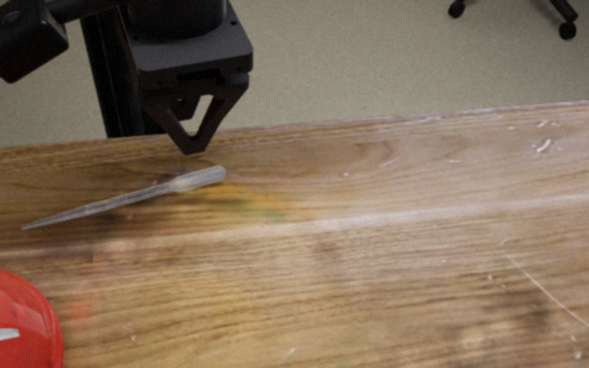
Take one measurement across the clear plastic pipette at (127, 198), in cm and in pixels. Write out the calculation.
Real span ~ 15.3 cm
Edges: (21, 228), (225, 171)
Span in the image = sqrt((225 - 21)**2 + (228 - 171)**2) = 212 px
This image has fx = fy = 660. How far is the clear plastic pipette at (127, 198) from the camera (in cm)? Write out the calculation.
Distance = focal length * real span / span in the image = 660 * 15.3 / 212 = 47.6 cm
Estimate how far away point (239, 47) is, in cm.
37.1
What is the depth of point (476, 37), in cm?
216.8
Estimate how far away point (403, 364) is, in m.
0.417
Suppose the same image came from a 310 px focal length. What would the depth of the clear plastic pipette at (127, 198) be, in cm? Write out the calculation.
Distance = focal length * real span / span in the image = 310 * 15.3 / 212 = 22.4 cm
